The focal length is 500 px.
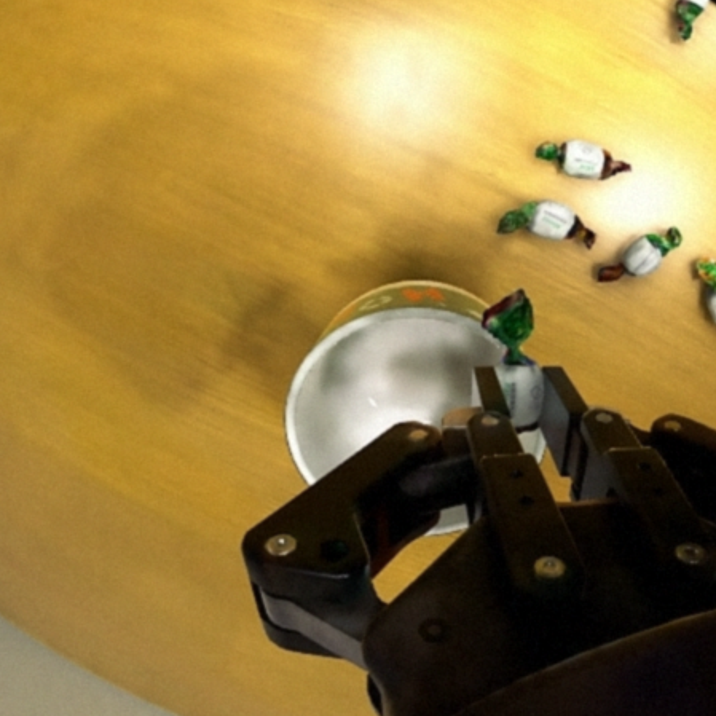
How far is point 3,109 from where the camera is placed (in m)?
0.280

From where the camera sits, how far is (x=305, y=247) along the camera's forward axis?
0.949 ft

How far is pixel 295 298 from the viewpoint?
30.2 cm

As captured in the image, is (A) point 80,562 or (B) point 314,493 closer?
(B) point 314,493

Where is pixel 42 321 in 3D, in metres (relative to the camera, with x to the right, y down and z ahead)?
(-0.245, -0.024, 0.337)

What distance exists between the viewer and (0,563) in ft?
1.567

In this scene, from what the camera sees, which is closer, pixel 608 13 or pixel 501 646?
pixel 501 646

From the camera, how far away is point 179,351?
1.072ft

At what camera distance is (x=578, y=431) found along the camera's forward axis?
12.6 cm

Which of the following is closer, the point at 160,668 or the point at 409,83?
the point at 409,83

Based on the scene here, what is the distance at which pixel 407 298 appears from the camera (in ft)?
0.711

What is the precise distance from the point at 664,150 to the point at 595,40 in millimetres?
76

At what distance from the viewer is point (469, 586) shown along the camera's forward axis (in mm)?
77

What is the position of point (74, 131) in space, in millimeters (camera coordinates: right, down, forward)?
(-196, -147, 280)

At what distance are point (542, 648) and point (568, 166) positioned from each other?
24.4cm

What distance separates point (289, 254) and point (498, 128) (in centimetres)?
14.0

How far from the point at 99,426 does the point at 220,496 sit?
112mm
